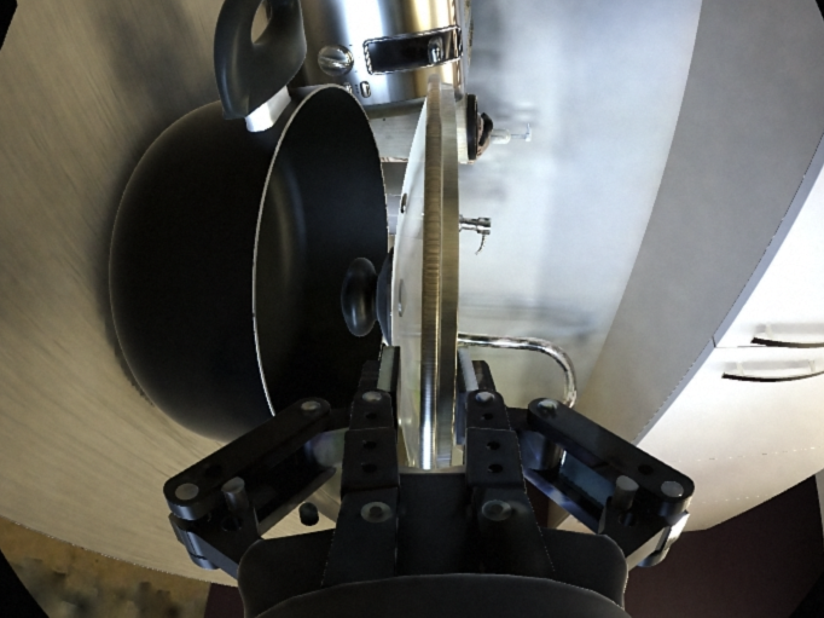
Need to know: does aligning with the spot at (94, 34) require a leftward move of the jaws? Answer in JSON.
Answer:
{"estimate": true}
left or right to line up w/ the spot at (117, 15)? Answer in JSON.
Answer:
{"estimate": "left"}
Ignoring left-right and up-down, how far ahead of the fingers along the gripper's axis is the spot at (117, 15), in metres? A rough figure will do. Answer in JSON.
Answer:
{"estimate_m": 0.06}
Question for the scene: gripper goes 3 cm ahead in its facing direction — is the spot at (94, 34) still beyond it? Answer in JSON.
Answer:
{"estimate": true}
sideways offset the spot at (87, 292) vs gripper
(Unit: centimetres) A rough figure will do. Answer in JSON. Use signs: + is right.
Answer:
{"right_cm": -18}
